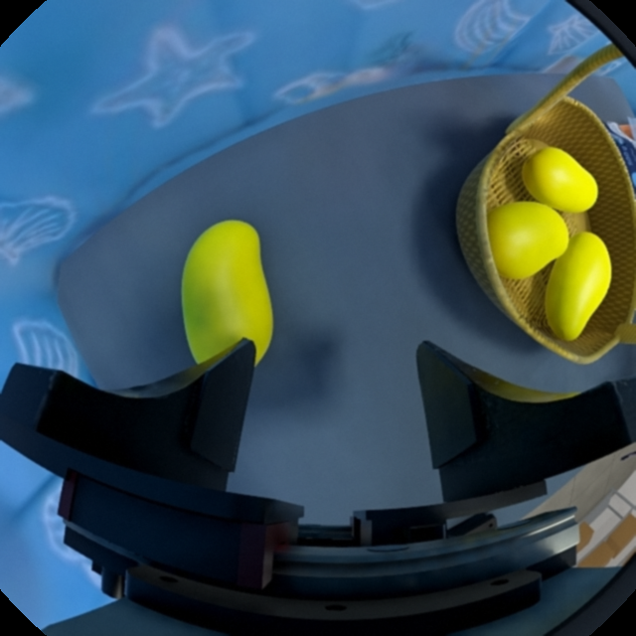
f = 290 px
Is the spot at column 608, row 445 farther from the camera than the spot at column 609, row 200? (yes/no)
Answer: No
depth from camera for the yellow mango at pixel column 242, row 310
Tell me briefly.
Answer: The depth is 18.0 cm.
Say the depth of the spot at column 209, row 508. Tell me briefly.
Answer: Roughly 2.5 cm.
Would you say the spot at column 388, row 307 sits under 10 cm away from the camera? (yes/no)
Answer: No
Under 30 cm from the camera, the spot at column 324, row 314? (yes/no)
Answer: Yes
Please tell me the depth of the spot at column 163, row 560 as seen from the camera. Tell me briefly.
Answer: Its depth is about 2.1 cm.
